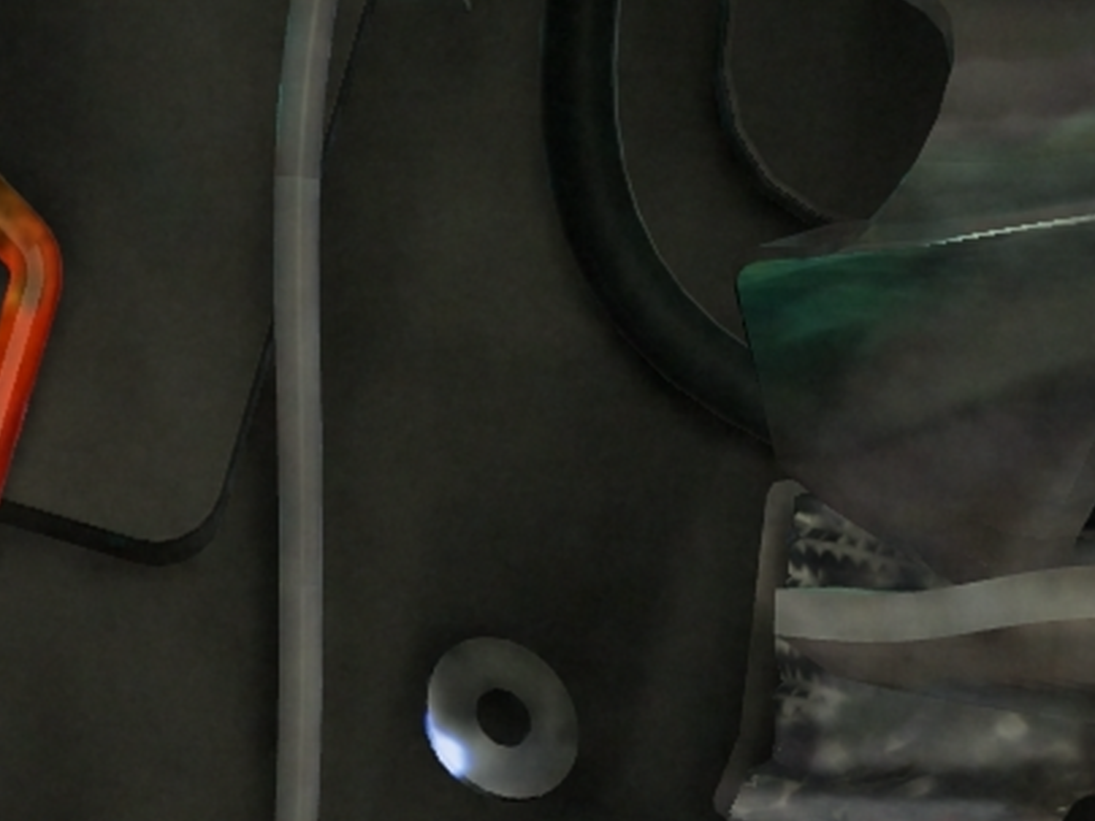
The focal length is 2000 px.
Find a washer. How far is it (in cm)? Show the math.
Position in the image: (532, 686)
Opposite edges: (439, 658), (560, 780)
Size in pixels = √((560 − 439)² + (780 − 658)²) = 172 px
True size ≈ 2.1 cm
Depth = focal length × true size / size in pixels = 2000 × 2.1 / 172 = 24.4 cm
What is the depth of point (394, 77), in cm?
24.0
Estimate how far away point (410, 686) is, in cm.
24.1
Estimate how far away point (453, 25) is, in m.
0.24
